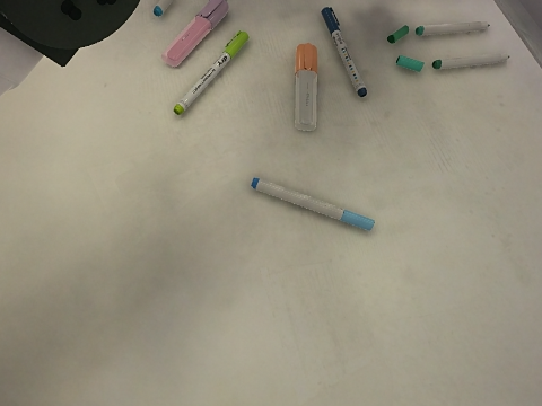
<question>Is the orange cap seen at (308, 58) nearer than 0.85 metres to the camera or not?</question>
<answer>yes</answer>
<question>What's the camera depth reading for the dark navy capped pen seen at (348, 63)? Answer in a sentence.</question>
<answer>In this image, the depth of the dark navy capped pen seen at (348, 63) is roughly 0.464 metres.</answer>
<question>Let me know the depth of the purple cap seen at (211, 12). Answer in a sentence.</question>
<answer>The distance from the camera to the purple cap seen at (211, 12) is 0.458 metres.</answer>
